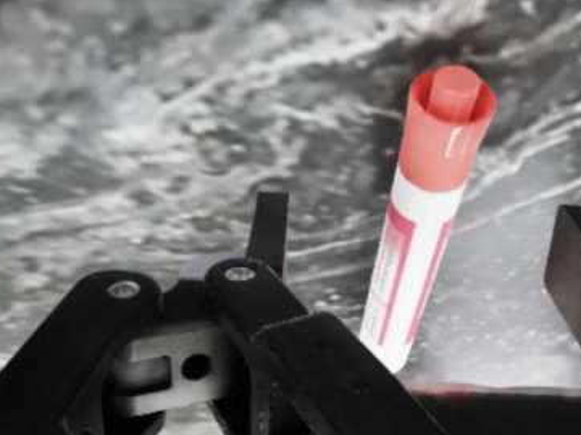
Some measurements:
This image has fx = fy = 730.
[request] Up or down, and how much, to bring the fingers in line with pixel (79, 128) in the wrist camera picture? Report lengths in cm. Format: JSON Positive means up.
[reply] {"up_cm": 2.0}
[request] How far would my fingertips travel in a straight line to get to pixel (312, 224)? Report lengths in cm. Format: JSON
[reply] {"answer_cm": 4.0}
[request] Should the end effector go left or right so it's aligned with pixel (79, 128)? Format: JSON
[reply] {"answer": "left"}
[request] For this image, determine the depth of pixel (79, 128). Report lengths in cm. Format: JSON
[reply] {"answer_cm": 17.9}
